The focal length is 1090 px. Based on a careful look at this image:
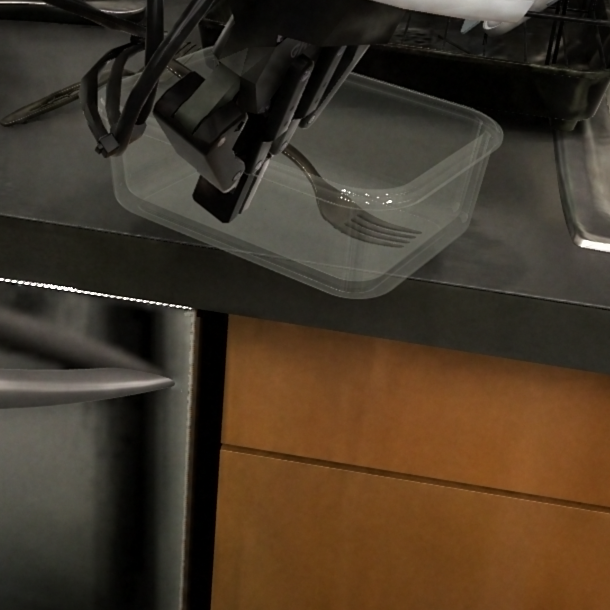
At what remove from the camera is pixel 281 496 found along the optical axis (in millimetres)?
667

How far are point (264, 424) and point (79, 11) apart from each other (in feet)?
1.162

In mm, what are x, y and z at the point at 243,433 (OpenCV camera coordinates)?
(-36, 76, 648)

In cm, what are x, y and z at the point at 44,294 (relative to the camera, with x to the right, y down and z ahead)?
(-14.1, -0.6, 59.1)

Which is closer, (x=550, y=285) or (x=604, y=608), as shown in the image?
(x=550, y=285)

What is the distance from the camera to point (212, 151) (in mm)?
398

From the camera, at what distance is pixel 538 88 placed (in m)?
0.704

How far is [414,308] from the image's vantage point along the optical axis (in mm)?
560

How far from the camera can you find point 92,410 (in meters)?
0.626

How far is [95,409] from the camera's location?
62.5cm

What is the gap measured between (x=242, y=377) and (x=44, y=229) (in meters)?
0.141

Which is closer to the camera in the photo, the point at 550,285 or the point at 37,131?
the point at 550,285

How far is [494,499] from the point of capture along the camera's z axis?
0.644 meters

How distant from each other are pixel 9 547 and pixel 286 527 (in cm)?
17.6

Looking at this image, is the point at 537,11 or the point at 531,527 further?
the point at 537,11

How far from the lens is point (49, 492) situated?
66.1 cm

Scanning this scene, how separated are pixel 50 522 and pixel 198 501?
92 mm

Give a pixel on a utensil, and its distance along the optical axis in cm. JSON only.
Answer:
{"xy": [32, 110], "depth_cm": 68.1}
